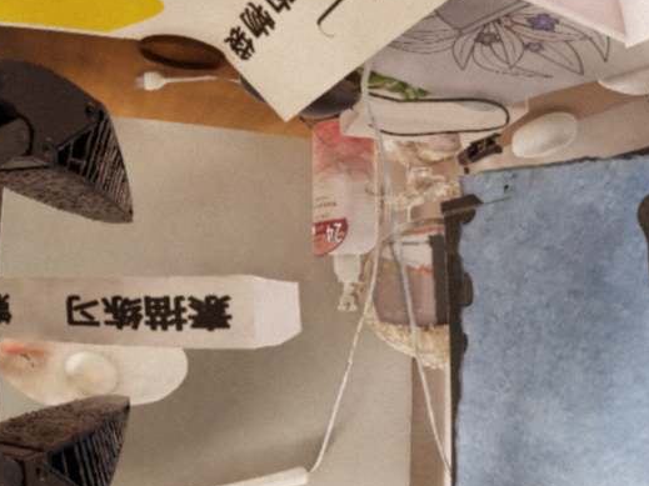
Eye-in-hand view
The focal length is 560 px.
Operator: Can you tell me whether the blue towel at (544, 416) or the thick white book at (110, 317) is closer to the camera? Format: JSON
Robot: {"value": "thick white book"}
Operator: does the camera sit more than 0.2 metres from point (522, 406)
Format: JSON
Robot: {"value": true}
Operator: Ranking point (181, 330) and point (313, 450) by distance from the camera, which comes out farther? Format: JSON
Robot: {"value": "point (313, 450)"}
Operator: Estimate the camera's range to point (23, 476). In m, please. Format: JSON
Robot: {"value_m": 0.108}
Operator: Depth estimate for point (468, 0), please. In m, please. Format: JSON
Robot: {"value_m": 0.263}
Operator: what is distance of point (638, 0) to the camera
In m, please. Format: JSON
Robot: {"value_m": 0.142}
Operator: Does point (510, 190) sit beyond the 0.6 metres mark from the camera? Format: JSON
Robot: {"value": false}
